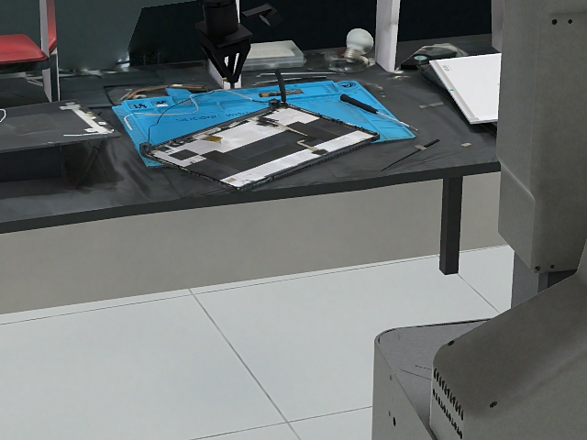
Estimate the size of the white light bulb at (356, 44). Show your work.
Real span ≈ 5.1 cm
Edge pixels: (349, 32), (363, 54)
Span in pixels = √((363 - 349)² + (54 - 32)²) = 26 px
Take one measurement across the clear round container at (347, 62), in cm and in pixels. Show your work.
Real span ≈ 7.4 cm
Edge pixels: (327, 62), (367, 62)
Span in pixels = 367 - 327 = 40 px
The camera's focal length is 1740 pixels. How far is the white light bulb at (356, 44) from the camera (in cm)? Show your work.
Distance from the camera = focal length · real span / span in pixels = 1740 · 5.1 / 26 = 341.3 cm
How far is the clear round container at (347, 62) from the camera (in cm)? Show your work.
Distance from the camera = focal length · real span / span in pixels = 1740 · 7.4 / 40 = 321.9 cm
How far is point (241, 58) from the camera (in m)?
2.987
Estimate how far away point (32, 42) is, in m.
3.038
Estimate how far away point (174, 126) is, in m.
2.910
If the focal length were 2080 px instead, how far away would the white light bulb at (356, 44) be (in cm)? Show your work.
Distance from the camera = focal length · real span / span in pixels = 2080 · 5.1 / 26 = 408.0 cm
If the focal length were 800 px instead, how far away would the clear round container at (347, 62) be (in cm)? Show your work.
Distance from the camera = focal length · real span / span in pixels = 800 · 7.4 / 40 = 148.0 cm
